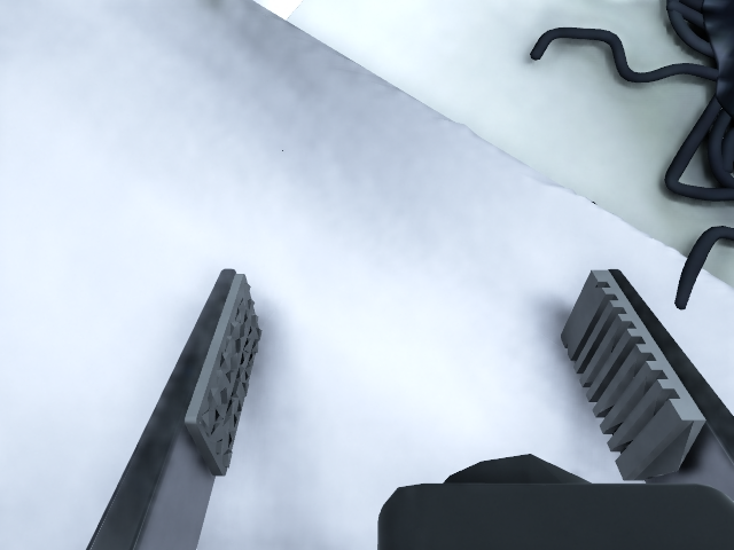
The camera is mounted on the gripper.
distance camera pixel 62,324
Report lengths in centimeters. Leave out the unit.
11.4
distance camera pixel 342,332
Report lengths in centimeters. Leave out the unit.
11.4
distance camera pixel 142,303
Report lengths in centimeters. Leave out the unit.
11.6
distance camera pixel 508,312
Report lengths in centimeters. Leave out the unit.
11.5
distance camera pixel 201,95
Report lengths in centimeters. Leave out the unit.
13.1
